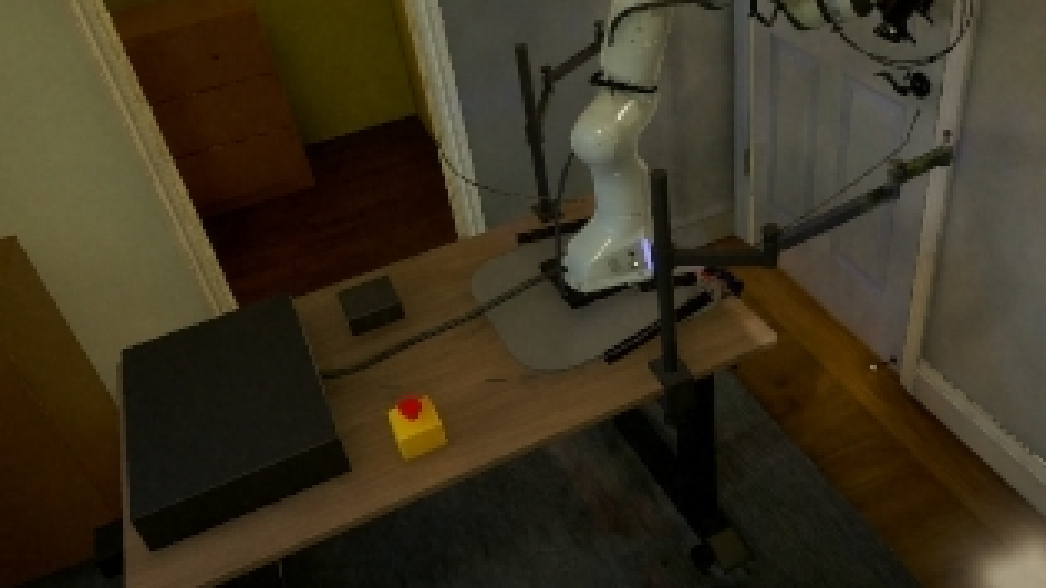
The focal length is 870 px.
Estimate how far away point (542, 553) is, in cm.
222.7
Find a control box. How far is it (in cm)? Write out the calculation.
Location: (204, 456)
Edges: (126, 454), (321, 385)
Size in the image = sqrt((321 - 126)**2 + (454 - 385)**2) = 207 px
Real size ~ 34.8 cm
Distance from the camera = focal length * real size / size in the image = 870 * 34.8 / 207 = 146.3 cm
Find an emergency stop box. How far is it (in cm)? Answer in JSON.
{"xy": [413, 420], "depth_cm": 152.3}
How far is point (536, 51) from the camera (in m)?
2.57
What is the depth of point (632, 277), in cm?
179.3
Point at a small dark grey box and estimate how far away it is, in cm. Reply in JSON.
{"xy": [376, 297], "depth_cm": 184.5}
